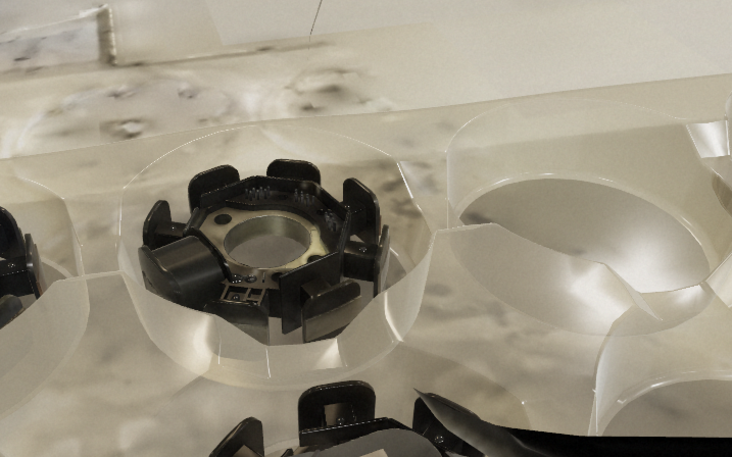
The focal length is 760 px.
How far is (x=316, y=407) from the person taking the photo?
0.201 m

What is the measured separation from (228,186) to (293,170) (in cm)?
2.9

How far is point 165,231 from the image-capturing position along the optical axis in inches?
10.26

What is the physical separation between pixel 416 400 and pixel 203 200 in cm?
11.2

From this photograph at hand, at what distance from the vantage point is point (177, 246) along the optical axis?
0.241 meters

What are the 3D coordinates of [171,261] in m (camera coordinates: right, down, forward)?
(-0.061, 0.010, 0.235)

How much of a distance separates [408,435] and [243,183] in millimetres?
158

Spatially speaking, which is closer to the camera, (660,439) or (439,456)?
(660,439)

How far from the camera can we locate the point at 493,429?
1.8cm

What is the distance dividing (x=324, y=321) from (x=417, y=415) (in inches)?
1.78

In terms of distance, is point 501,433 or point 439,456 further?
point 439,456

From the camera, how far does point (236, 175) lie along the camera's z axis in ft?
0.941

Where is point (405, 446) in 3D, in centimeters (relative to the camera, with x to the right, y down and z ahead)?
(0.7, 3.8, 13.3)

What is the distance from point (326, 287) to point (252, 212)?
0.050 m

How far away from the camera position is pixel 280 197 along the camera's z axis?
0.908 feet

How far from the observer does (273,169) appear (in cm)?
28.9

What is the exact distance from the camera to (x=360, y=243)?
0.257 m

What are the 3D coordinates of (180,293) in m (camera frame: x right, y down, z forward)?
(-0.056, 0.020, 0.227)

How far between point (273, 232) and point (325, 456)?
0.496 feet

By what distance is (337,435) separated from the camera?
0.617 feet
